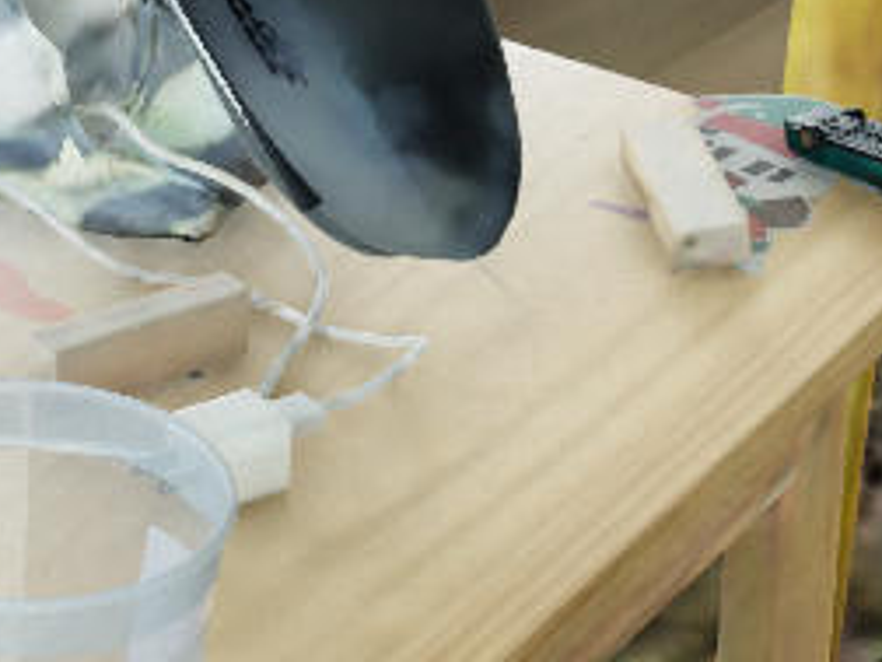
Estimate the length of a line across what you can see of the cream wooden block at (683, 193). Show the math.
Physical size ≈ 2.8 cm
Opposite edges: (647, 212), (724, 172)
Size in pixels = sqrt((724 - 647)^2 + (212 - 172)^2) = 87 px
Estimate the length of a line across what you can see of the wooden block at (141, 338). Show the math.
Physical size ≈ 2.7 cm
Opposite edges: (129, 301), (157, 384)
Size in pixels = sqrt((157 - 129)^2 + (384 - 301)^2) = 88 px
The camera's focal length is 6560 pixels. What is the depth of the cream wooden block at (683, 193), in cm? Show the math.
Depth = focal length * physical size / size in pixels = 6560 * 2.8 / 87 = 211.1 cm
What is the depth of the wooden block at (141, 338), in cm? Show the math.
Depth = focal length * physical size / size in pixels = 6560 * 2.7 / 88 = 201.3 cm
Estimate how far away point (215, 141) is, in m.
2.101
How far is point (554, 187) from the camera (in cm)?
214.1
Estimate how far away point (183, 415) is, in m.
1.942
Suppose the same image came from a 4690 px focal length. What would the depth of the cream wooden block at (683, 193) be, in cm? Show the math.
Depth = focal length * physical size / size in pixels = 4690 * 2.8 / 87 = 150.9 cm
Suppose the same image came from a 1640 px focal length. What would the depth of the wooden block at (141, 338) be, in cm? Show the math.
Depth = focal length * physical size / size in pixels = 1640 * 2.7 / 88 = 50.3 cm
